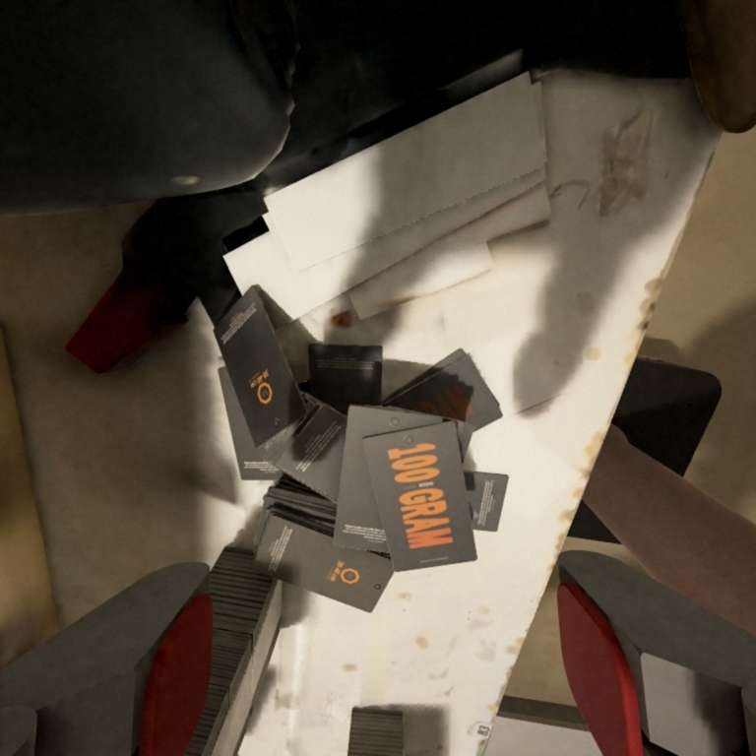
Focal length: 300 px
**Wider than 9.3 cm? I mean the dark grey card located at (423,504).
Options: No | Yes**
No

**From the dark grey card located at (423,504), how far is the white papers located at (377,238)?
Options: 15.6 cm | 36.0 cm | 23.7 cm**
15.6 cm

**Find the distance between the dark grey card located at (423,504) and the camera.
Options: 30.1 cm | 16.7 cm | 9.2 cm**
16.7 cm

**Where along the depth axis is the white papers, counting from the camera?
Options: 1.9 cm | 8.5 cm | 17.8 cm | 4.0 cm**
17.8 cm

